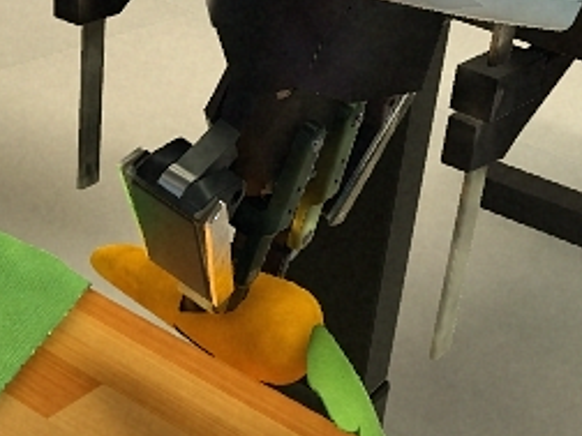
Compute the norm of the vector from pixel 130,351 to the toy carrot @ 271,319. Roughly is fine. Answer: Around 0.11 m, point to point.
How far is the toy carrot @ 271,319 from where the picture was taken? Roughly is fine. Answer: The toy carrot @ 271,319 sits about 0.41 m away.
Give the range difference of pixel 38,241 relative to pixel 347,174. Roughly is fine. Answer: Approximately 1.21 m.
